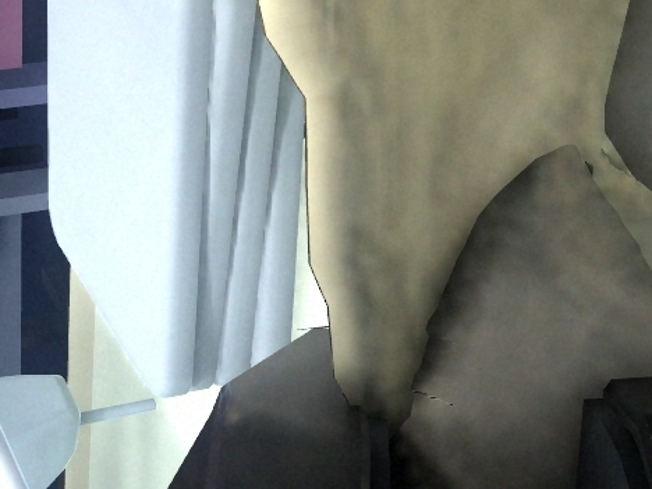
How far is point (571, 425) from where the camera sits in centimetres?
8.5

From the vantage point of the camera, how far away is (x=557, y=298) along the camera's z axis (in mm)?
84

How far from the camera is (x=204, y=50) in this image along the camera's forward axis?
2.871ft

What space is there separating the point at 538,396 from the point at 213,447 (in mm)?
19

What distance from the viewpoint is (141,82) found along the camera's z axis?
3.043ft

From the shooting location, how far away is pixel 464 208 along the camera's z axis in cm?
8.3

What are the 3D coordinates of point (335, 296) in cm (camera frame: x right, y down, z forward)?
(0.0, 0.3, 7.8)

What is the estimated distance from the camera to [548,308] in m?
0.084

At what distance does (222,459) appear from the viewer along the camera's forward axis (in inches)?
2.89

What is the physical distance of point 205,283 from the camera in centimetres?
96.1

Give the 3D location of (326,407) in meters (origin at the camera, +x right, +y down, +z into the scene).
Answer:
(0.000, 0.008, 0.081)

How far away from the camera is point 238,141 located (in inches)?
35.83

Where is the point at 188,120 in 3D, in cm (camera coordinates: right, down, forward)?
(-7.6, -6.8, 89.3)
